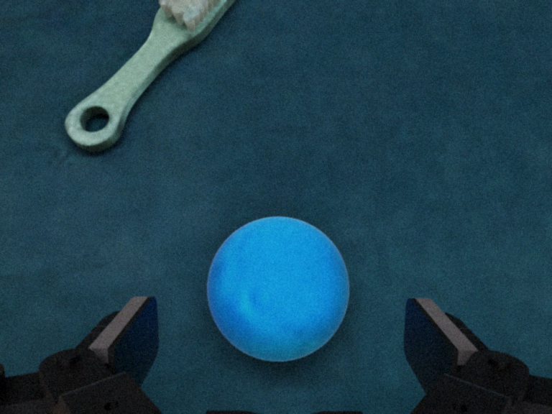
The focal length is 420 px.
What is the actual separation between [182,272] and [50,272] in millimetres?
70

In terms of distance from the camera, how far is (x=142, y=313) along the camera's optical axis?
0.13 meters

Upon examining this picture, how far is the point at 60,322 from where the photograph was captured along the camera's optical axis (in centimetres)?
21.3

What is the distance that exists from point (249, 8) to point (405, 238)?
0.18 m

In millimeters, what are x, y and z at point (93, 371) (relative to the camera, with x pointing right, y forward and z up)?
(-41, 93, -37)

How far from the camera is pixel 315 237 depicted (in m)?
0.17

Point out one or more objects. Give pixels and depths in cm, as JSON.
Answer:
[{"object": "light green brush", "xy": [117, 93], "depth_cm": 24.7}, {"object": "blue ball", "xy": [263, 282], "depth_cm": 15.8}]

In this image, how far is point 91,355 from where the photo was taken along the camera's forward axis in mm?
100

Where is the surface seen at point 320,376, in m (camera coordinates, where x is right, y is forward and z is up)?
(0.022, 0.206, -0.084)

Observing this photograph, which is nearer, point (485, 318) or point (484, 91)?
point (485, 318)

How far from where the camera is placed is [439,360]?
113 mm

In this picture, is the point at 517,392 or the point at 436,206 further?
the point at 436,206

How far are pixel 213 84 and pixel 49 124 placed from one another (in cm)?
10.1

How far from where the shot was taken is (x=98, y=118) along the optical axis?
252mm

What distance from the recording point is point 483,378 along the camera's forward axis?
0.298 ft

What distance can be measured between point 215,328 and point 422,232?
0.12 metres

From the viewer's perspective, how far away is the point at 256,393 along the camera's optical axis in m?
0.20
